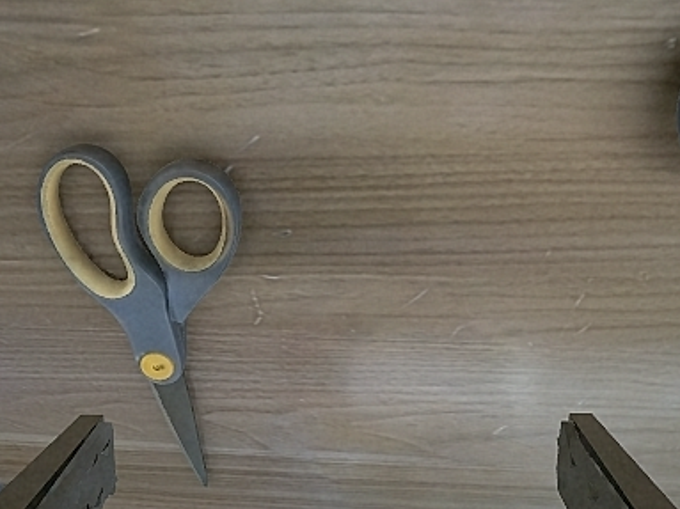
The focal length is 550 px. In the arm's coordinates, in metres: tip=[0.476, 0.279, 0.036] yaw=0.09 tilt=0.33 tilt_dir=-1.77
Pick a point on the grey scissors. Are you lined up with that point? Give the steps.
Grey scissors: at (164, 309)
Spot straight below the gripper: (379, 180)
Error right in the image ≈ -0.094 m
Error up in the image ≈ -0.063 m
Image right, in the arm's axes = (cos(yaw), sin(yaw)) = (cos(0.09), sin(0.09)) = (0.996, 0.090)
Image up, in the arm's axes = (-sin(yaw), cos(yaw)) = (-0.090, 0.996)
Move = error right × image right + error up × image up = -0.094 × (0.996, 0.090) + (-0.063) × (-0.090, 0.996) = (-0.088, -0.071) m
Goal = tip + move = (0.476, 0.279) + (-0.088, -0.071) = (0.388, 0.208) m
Length of the move = √((-0.088)² + (-0.071)²) = 0.113 m
Lined up (within 0.02 m)? 0.113 ≥ 0.02, so no
